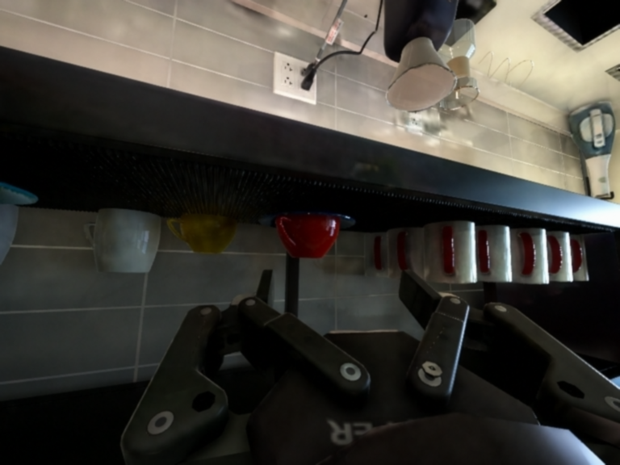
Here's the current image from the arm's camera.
What's the spatial distance between the coffee grinder at column 412, row 25 and the white cup at column 126, row 243?
Options: 0.370 metres | 0.711 metres | 2.623 metres | 1.366 metres
0.711 metres
What's the spatial distance between the grinder hopper at column 437, row 81 and point column 357, row 60?
Options: 0.527 metres | 0.169 metres | 0.298 metres
0.298 metres
What's the spatial distance between the handheld vacuum at column 600, row 133 and point column 379, row 391?
Options: 1.647 metres | 0.803 metres
1.647 metres
